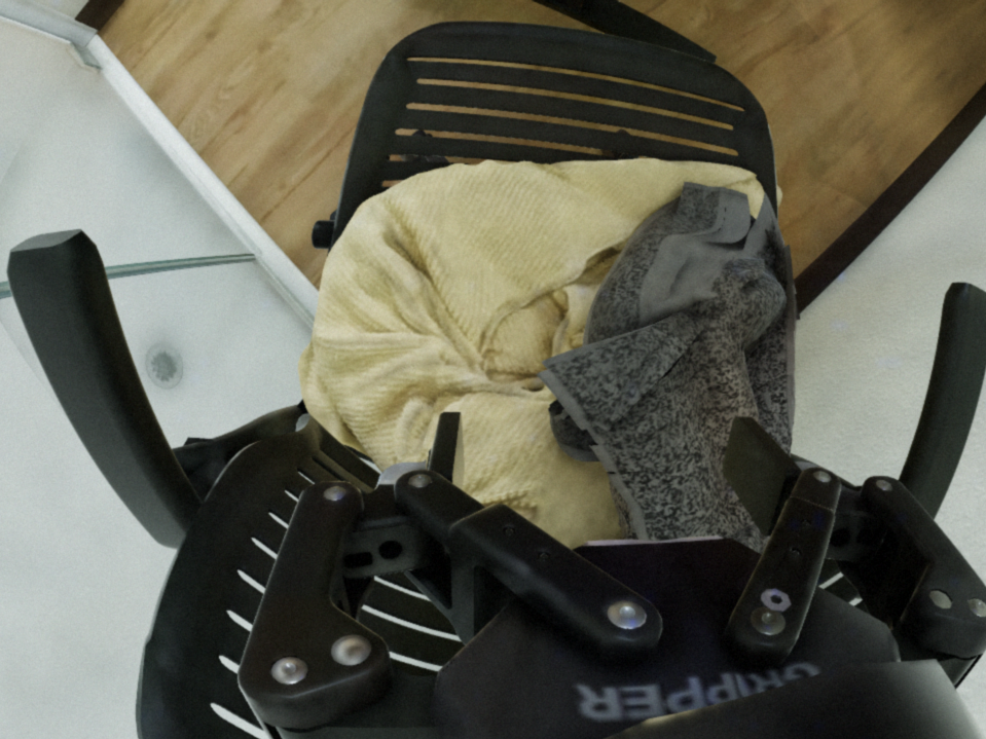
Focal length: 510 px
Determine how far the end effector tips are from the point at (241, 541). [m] My estimate: 0.214 m.
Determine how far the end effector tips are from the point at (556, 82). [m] My estimate: 0.390 m.
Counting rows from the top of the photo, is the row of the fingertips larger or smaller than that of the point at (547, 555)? The row number is smaller for the fingertips.
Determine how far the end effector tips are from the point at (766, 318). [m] My estimate: 0.228 m.
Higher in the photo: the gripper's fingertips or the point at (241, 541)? In the photo, the gripper's fingertips appear higher than the point at (241, 541).
